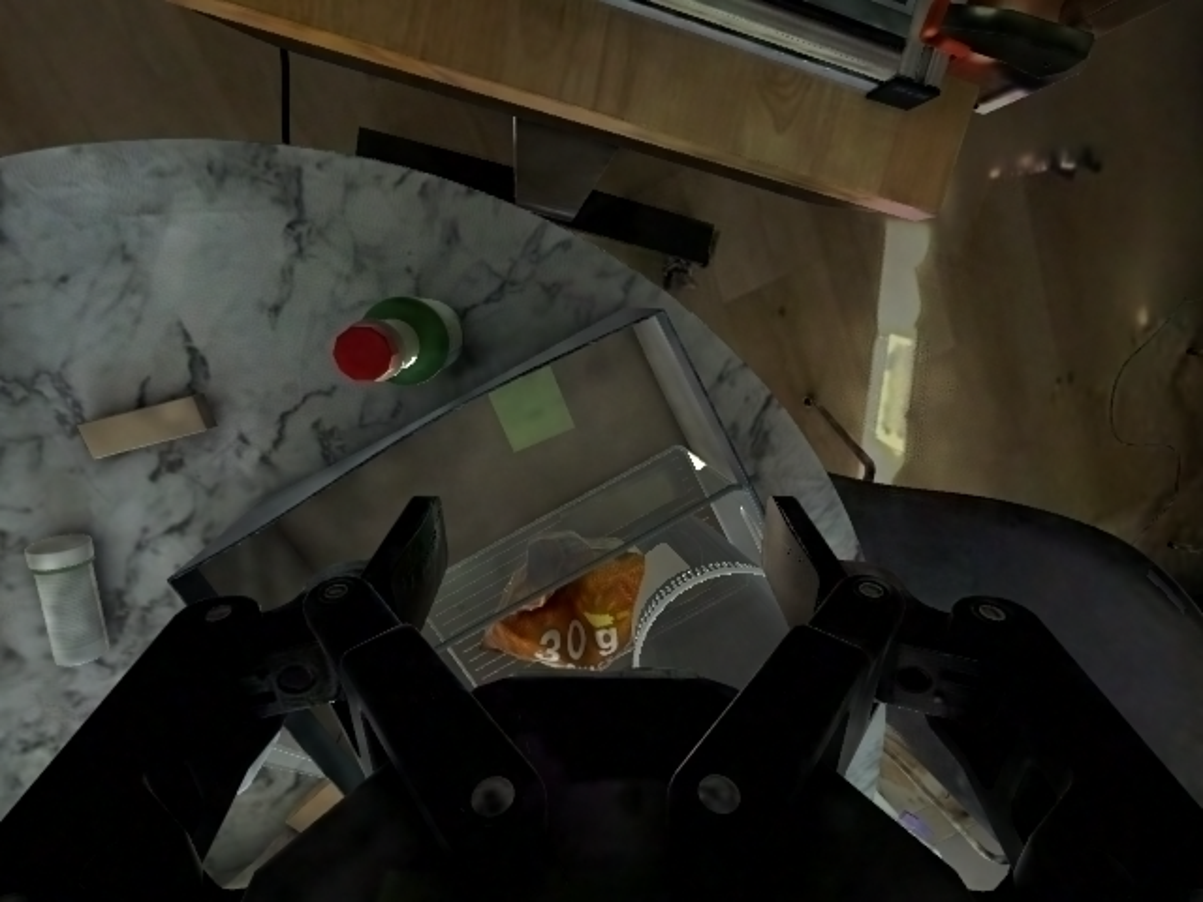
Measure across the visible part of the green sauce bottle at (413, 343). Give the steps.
Physical span ≈ 4.8 cm
Endpoints: (389, 297), (432, 377)
Span in pixels = √((432 − 389)² + (377 − 297)²) = 91 px
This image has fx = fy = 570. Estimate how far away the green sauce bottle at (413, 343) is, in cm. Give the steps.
Depth = focal length × physical span / span in pixels = 570 × 4.8 / 91 = 30.1 cm
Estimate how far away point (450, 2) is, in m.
0.386
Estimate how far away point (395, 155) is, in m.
0.929
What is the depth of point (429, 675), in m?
0.082
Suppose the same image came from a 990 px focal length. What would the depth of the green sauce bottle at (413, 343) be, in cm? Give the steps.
Depth = focal length × physical span / span in pixels = 990 × 4.8 / 91 = 52.2 cm
